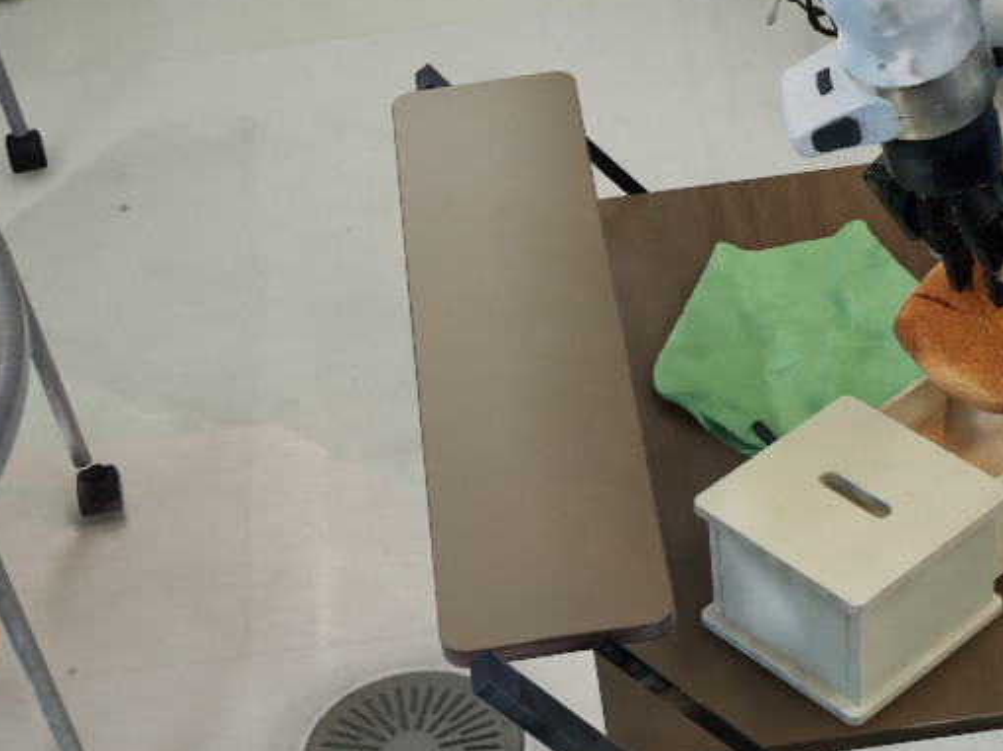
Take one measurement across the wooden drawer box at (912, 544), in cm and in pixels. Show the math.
Actual size ≈ 18.3 cm
Opposite edges: (811, 417), (981, 630)
Size in pixels = sqrt((981 - 811)^2 + (630 - 417)^2) = 273 px
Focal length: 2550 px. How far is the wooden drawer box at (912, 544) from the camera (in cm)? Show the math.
Distance = focal length * actual size / size in pixels = 2550 * 18.3 / 273 = 170.9 cm
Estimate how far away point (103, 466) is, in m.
2.926
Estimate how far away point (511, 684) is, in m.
1.562
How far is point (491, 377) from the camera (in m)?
1.762
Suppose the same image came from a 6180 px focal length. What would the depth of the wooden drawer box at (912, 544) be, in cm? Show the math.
Distance = focal length * actual size / size in pixels = 6180 * 18.3 / 273 = 414.3 cm
